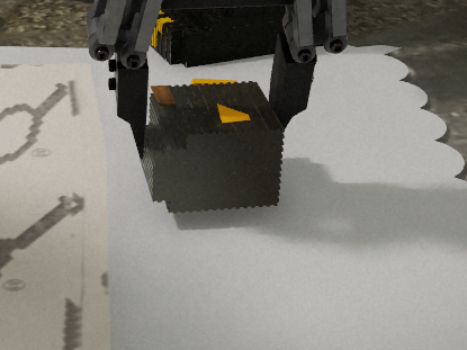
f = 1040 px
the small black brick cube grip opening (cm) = 6
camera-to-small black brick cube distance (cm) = 43
